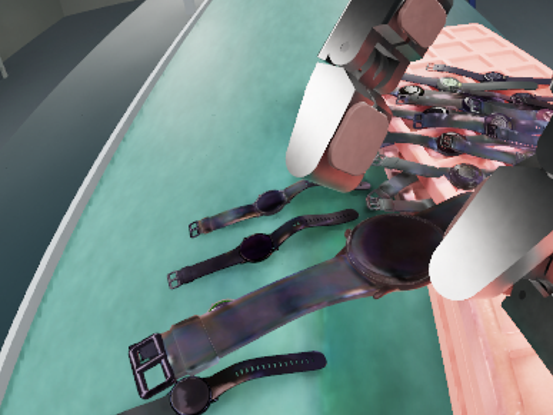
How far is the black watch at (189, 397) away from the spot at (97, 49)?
113.1 centimeters
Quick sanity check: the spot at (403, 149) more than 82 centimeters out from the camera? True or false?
False
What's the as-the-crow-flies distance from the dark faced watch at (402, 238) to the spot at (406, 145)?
37.8 centimeters
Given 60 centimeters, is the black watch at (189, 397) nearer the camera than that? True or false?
True
